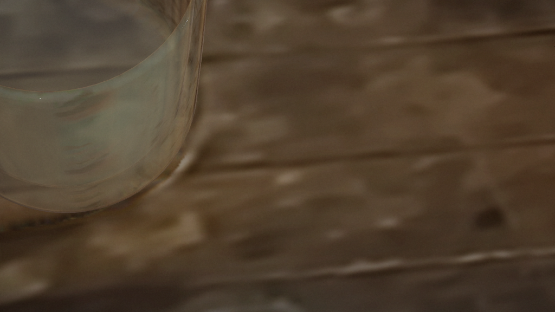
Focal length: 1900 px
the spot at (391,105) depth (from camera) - 0.57 m
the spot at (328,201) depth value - 0.56 m
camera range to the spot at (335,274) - 0.55 m
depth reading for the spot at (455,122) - 0.57 m
